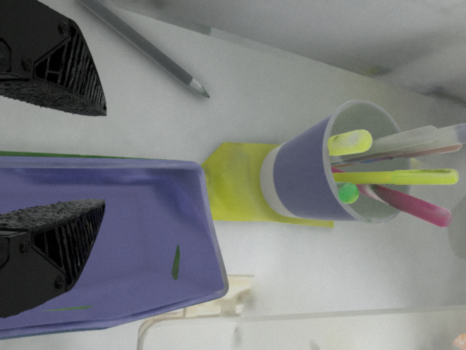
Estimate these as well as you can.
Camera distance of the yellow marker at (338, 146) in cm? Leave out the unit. 26.1
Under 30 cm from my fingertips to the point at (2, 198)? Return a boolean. true
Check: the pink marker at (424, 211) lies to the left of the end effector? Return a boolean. false
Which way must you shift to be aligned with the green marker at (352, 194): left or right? right
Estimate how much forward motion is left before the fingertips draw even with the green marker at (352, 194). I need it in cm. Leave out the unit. 8.8
